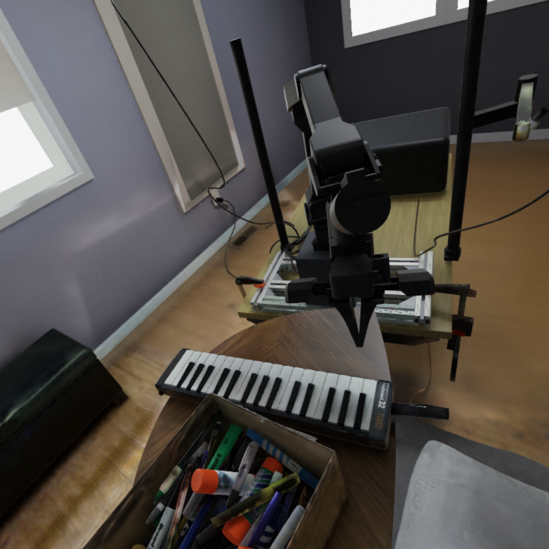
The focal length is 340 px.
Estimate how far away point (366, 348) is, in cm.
60.7
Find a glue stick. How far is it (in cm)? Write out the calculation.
Location: (217, 480)
Edge pixels: (191, 480), (232, 484)
Size in the image = √((232 − 191)² + (484 − 480)²) = 41 px
Real size ≈ 5.2 cm
Distance from the camera = focal length × real size ÷ size in the image = 340 × 5.2 ÷ 41 = 43.1 cm
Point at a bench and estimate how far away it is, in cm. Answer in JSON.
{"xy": [7, 420], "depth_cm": 147.1}
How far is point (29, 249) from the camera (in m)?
1.822
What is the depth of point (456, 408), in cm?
142.6
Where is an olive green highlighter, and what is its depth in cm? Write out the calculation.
Location: (217, 522)
Edge pixels: (212, 524), (273, 490)
Size in the image = √((273 − 212)² + (524 − 490)²) = 70 px
Real size ≈ 7.8 cm
Distance from the camera = focal length × real size ÷ size in the image = 340 × 7.8 ÷ 70 = 37.9 cm
